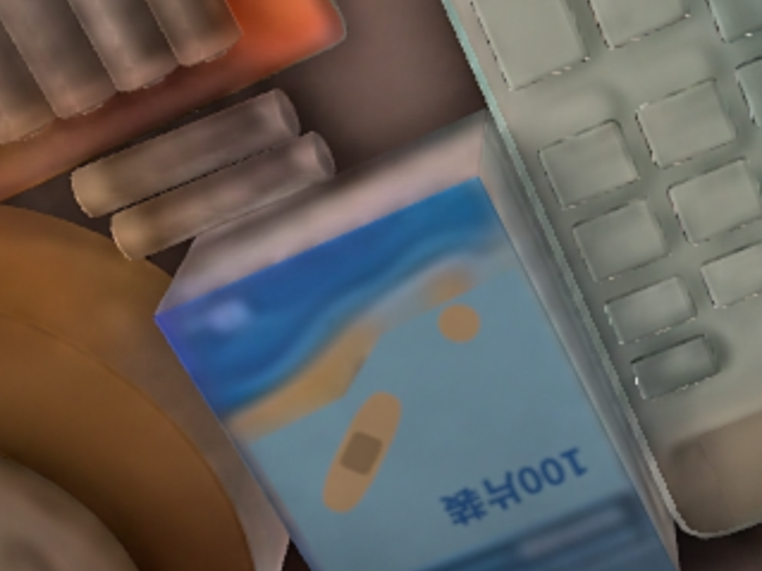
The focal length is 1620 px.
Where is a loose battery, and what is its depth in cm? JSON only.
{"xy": [216, 130], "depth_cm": 33.4}
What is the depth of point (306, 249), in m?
0.310
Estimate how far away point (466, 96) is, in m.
0.341
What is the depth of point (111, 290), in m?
0.337
